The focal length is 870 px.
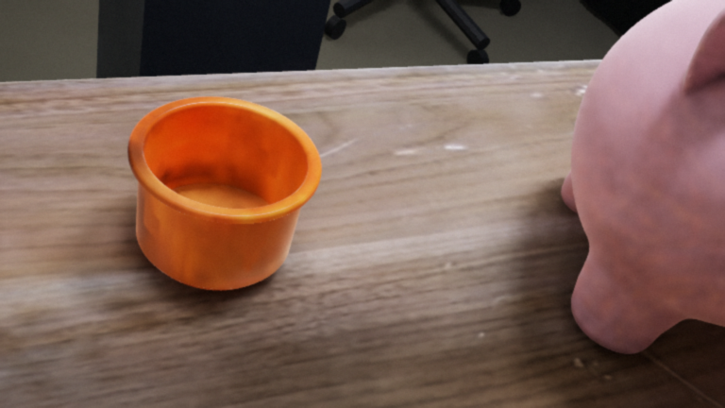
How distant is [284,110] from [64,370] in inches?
6.07

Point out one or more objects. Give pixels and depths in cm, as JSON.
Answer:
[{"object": "orange cup", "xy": [249, 174], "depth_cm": 30.6}]

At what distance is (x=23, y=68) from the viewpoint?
1776 millimetres

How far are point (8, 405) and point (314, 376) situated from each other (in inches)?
3.36

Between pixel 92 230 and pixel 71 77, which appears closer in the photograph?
pixel 92 230

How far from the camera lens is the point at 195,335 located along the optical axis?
0.26m

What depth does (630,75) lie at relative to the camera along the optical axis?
280 millimetres

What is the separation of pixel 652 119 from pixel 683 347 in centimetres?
9.5

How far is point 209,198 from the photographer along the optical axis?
30.4 cm

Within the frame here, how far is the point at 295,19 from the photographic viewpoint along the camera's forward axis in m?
0.65

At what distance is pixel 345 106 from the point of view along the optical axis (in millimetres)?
373

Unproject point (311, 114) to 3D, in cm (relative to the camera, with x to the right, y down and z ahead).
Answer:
(-2.1, -3.7, 36.3)

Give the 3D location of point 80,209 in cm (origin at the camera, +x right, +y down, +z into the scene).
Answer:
(-9.5, 0.2, 29.2)

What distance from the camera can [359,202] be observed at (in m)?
0.33

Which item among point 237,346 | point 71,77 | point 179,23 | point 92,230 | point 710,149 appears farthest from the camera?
point 71,77

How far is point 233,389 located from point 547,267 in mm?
132

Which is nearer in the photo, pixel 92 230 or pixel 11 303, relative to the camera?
pixel 11 303

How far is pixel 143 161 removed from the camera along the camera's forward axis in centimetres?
25.8
